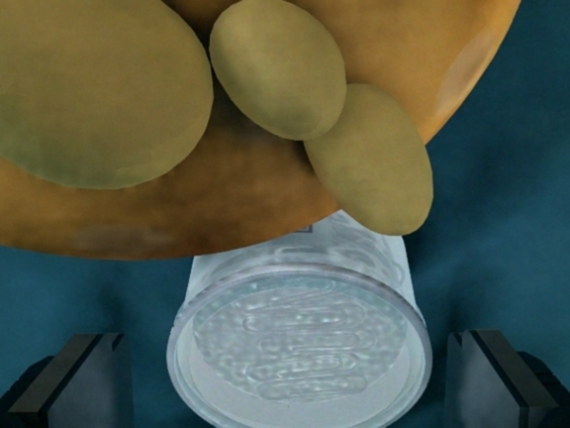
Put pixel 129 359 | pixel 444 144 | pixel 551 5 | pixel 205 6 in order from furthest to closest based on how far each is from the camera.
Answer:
pixel 129 359, pixel 444 144, pixel 551 5, pixel 205 6

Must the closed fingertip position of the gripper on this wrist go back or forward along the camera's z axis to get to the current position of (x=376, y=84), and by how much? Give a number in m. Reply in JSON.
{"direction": "back", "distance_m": 0.095}

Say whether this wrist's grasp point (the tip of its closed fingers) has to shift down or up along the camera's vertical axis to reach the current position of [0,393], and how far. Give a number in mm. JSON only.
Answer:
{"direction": "down", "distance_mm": 24}

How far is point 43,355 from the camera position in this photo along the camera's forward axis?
0.675ft

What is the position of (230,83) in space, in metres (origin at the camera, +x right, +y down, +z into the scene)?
(-0.004, -0.009, 0.044)

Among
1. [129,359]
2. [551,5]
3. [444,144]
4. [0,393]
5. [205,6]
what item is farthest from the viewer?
[0,393]

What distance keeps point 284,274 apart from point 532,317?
93 mm

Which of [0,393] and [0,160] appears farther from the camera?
[0,393]

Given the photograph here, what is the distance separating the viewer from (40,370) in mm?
134

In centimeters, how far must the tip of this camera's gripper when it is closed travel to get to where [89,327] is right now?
7.5

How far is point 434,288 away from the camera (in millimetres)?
185

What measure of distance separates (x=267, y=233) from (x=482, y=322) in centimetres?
13.8

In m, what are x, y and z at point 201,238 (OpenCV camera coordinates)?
(-0.008, 0.002, 0.066)

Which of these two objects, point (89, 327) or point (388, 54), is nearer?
point (388, 54)

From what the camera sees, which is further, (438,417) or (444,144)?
(438,417)

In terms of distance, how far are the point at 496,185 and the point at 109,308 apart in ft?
0.37

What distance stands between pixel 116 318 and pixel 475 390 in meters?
0.11

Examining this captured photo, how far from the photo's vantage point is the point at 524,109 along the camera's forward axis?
15.1cm

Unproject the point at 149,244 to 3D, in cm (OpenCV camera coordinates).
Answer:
(-1.3, 0.3, 6.6)

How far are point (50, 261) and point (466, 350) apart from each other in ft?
0.37

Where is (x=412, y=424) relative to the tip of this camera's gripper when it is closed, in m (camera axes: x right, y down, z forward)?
(0.042, 0.036, 0.071)

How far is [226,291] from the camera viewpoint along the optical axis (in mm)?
137

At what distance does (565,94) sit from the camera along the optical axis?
0.15m

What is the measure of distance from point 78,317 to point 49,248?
13.6 centimetres

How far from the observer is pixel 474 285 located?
0.603 feet

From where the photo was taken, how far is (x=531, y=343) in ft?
0.65

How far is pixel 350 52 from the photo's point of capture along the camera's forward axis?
0.05m
